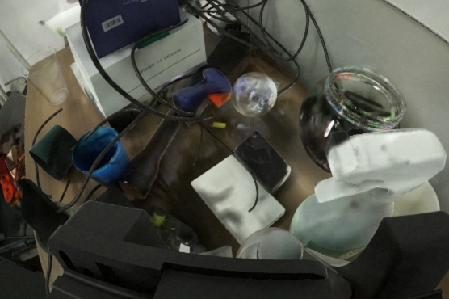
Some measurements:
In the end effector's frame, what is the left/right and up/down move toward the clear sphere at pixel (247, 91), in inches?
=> 1.4 inches left; 1.7 inches up
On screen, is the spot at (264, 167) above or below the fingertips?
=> above
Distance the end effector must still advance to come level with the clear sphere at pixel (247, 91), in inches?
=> approximately 9.2 inches
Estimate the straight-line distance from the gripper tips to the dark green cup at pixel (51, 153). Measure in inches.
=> approximately 15.0 inches
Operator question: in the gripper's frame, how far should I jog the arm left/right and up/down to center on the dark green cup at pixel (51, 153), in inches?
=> 13.8 inches left; 1.3 inches down
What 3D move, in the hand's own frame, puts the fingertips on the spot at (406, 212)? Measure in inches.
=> 8.0 inches right; 4.2 inches down; 5.9 inches forward
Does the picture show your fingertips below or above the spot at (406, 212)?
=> below
